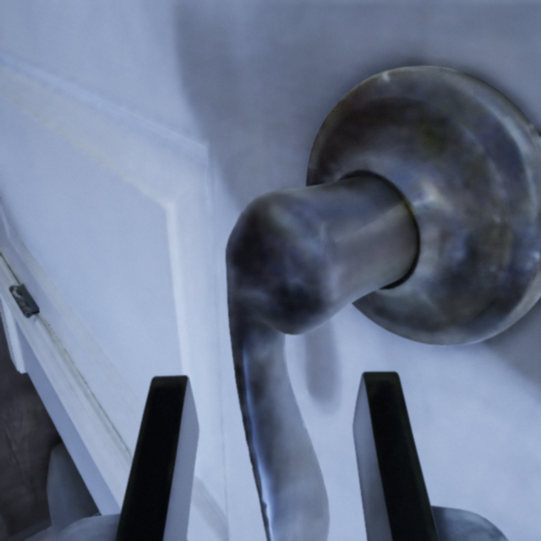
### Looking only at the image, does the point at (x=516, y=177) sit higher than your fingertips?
yes

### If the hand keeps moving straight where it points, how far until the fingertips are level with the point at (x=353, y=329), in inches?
1.6 in

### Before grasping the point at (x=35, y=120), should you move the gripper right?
no

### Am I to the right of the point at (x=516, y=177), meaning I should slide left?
no

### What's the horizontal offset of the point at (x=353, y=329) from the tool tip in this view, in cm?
2.5 cm right

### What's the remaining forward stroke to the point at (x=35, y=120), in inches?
12.1 in

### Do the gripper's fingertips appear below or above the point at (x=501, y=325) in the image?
below

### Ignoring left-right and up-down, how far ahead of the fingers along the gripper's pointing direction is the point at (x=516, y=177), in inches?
0.6 in

